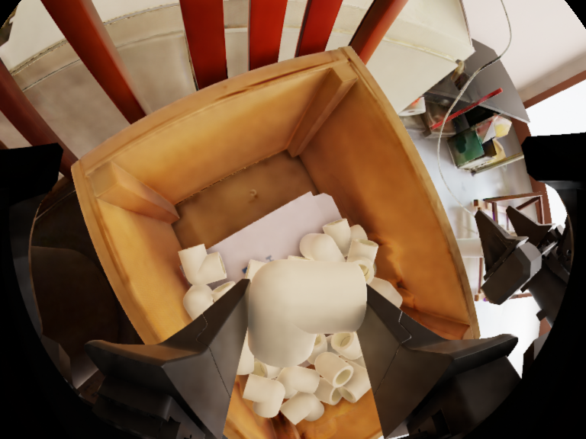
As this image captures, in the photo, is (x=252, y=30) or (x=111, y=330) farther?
(x=111, y=330)

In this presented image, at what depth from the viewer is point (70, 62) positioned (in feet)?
0.719

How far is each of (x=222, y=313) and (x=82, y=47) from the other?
8.64 inches

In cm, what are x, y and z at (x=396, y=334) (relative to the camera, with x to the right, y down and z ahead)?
(3.4, 3.7, 6.7)

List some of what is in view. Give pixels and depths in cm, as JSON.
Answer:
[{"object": "white pipe fitting", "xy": [305, 402], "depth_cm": 23.8}, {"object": "reddish brown wooden chair", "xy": [98, 63], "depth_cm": 12.6}]

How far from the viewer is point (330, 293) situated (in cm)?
8.9

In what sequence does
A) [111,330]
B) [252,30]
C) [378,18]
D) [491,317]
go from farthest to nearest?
[491,317]
[111,330]
[378,18]
[252,30]

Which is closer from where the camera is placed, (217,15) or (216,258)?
(217,15)

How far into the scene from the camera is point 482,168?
105.5 centimetres

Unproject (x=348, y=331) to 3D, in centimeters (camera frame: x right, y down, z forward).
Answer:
(2.4, 4.8, 9.4)

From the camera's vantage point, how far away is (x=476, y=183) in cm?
116.5

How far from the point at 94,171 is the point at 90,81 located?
33.1 centimetres

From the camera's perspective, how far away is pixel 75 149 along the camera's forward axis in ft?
1.548

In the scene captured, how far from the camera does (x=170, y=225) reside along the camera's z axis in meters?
0.383

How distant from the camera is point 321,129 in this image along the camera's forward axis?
1.103 feet

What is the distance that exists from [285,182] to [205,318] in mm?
381

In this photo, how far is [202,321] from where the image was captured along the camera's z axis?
0.246 ft

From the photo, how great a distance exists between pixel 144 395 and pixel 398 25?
53.9 centimetres
